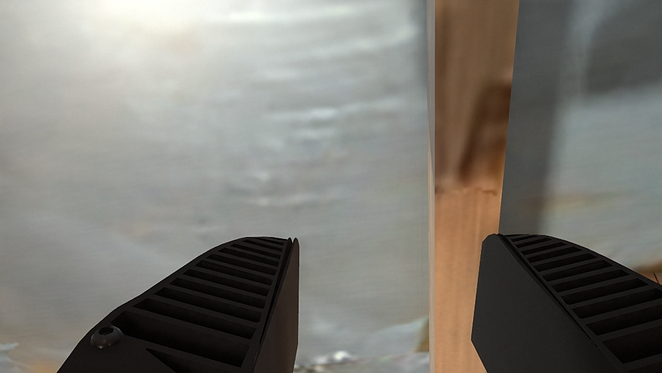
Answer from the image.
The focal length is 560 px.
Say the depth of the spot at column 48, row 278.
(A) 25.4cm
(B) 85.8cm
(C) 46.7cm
A
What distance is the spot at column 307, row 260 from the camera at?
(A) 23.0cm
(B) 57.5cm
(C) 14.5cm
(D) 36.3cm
A
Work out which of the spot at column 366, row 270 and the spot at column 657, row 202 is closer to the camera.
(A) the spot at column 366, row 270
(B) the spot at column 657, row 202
B
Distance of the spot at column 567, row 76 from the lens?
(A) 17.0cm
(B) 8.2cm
A
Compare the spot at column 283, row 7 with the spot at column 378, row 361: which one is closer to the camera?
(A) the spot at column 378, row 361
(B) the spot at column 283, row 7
B
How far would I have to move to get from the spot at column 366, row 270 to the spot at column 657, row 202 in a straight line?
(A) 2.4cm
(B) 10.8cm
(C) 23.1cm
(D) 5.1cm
B
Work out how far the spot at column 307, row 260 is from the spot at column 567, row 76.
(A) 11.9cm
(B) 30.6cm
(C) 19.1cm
A
